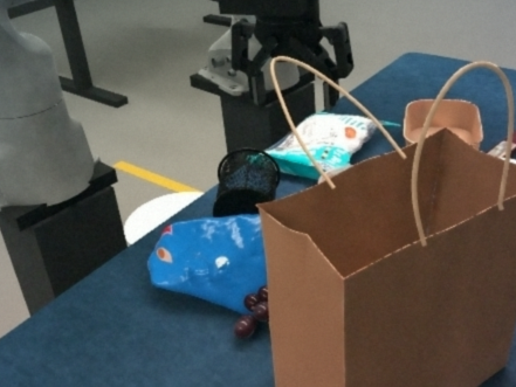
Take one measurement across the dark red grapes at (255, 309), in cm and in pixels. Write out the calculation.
Real size ≈ 6.1 cm
Endpoints: (245, 338), (264, 285)
Size in the image = √((264 − 245)² + (338 − 285)²) = 56 px
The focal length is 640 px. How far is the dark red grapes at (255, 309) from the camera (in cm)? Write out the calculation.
Distance = focal length × real size ÷ size in the image = 640 × 6.1 ÷ 56 = 69.7 cm
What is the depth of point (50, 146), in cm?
92.4
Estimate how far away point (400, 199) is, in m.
0.598
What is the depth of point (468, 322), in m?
0.541
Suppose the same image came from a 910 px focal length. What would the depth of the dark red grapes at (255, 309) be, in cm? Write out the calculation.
Distance = focal length × real size ÷ size in the image = 910 × 6.1 ÷ 56 = 99.1 cm
